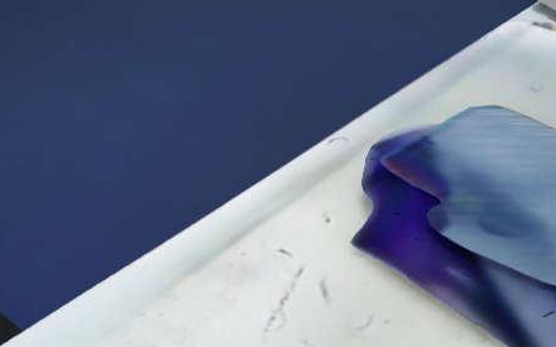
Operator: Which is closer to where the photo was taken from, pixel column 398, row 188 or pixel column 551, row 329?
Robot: pixel column 551, row 329
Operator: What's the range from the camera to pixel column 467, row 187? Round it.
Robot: around 43 cm
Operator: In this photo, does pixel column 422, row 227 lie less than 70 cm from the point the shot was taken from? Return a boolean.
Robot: true
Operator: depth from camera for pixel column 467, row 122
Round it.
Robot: around 50 cm
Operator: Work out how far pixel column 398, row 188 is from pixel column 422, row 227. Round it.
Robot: around 4 cm
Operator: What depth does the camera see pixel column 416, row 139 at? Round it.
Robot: around 47 cm
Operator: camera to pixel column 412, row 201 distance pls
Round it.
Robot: around 42 cm
